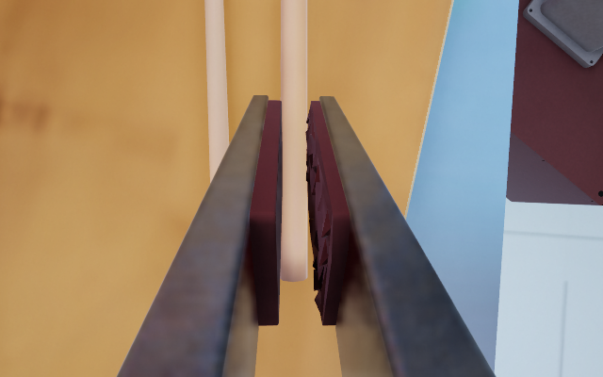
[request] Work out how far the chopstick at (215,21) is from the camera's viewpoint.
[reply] Approximately 99 mm
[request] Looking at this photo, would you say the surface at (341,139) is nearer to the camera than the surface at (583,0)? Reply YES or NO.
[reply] YES
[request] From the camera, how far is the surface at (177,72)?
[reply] Approximately 104 mm
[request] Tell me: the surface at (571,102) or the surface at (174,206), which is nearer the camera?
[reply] The surface at (174,206)
